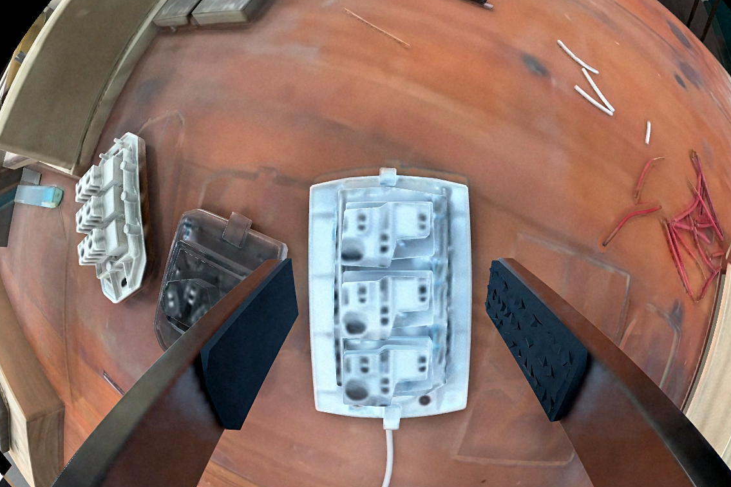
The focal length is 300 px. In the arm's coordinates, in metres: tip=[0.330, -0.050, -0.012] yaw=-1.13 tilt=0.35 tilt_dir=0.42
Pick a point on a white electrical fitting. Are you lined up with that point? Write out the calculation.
White electrical fitting: pixel (406, 332)
Spot straight below the gripper: (390, 285)
Error right in the picture ≈ 0.006 m
Error up in the picture ≈ -0.020 m
Picture right, in the arm's axes = (cos(yaw), sin(yaw)) = (cos(-1.13), sin(-1.13)) = (0.427, -0.904)
Picture up, in the arm's axes = (-sin(yaw), cos(yaw)) = (0.904, 0.427)
Move = error right · picture right + error up · picture up = 0.006 · (0.427, -0.904) + (-0.020) · (0.904, 0.427) = (-0.016, -0.014) m
Target = tip + move = (0.330, -0.050) + (-0.016, -0.014) = (0.314, -0.064) m
Length of the move = √((-0.016)² + (-0.014)²) = 0.021 m
Lined up (within 0.02 m)? 0.021 ≥ 0.02, so no
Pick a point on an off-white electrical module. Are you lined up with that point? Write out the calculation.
Off-white electrical module: pixel (111, 252)
Spot straight below the gripper: (390, 285)
Error right in the picture ≈ -0.151 m
Error up in the picture ≈ 0.019 m
Picture right, in the arm's axes = (cos(yaw), sin(yaw)) = (cos(-1.13), sin(-1.13)) = (0.427, -0.904)
Picture up, in the arm's axes = (-sin(yaw), cos(yaw)) = (0.904, 0.427)
Move = error right · picture right + error up · picture up = -0.151 · (0.427, -0.904) + 0.019 · (0.904, 0.427) = (-0.047, 0.145) m
Target = tip + move = (0.330, -0.050) + (-0.047, 0.145) = (0.283, 0.095) m
Length of the move = √((-0.047)² + 0.145²) = 0.152 m
Lined up (within 0.02 m)? 0.152 ≥ 0.02, so no
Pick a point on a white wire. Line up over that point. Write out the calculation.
White wire: pixel (389, 456)
Spot straight below the gripper: (390, 285)
Error right in the picture ≈ -0.001 m
Error up in the picture ≈ -0.091 m
Picture right, in the arm's axes = (cos(yaw), sin(yaw)) = (cos(-1.13), sin(-1.13)) = (0.427, -0.904)
Picture up, in the arm's axes = (-sin(yaw), cos(yaw)) = (0.904, 0.427)
Move = error right · picture right + error up · picture up = -0.001 · (0.427, -0.904) + (-0.091) · (0.904, 0.427) = (-0.083, -0.038) m
Target = tip + move = (0.330, -0.050) + (-0.083, -0.038) = (0.247, -0.088) m
Length of the move = √((-0.083)² + (-0.038)²) = 0.091 m
Lined up before moving (within 0.02 m)? 0.091 ≥ 0.02, so no
